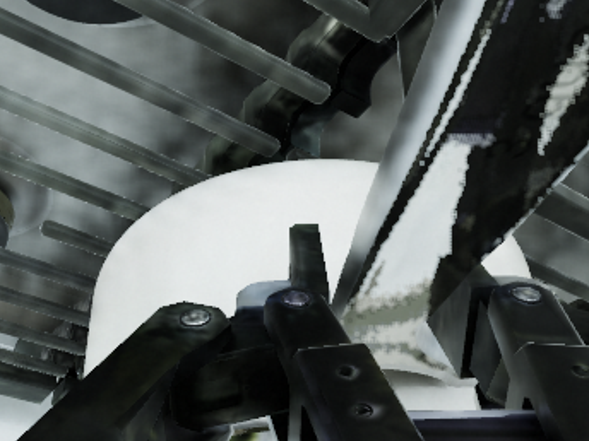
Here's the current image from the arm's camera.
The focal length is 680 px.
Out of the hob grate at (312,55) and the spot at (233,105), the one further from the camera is the spot at (233,105).
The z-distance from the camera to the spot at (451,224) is 0.103 meters.
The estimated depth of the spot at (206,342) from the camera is 0.115 meters.
